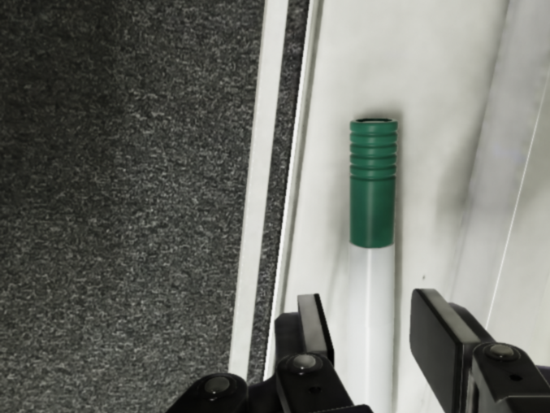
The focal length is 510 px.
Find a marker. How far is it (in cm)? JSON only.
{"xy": [368, 362], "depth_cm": 18.8}
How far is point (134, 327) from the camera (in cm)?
87.1
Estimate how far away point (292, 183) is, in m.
0.17
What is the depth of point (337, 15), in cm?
16.4
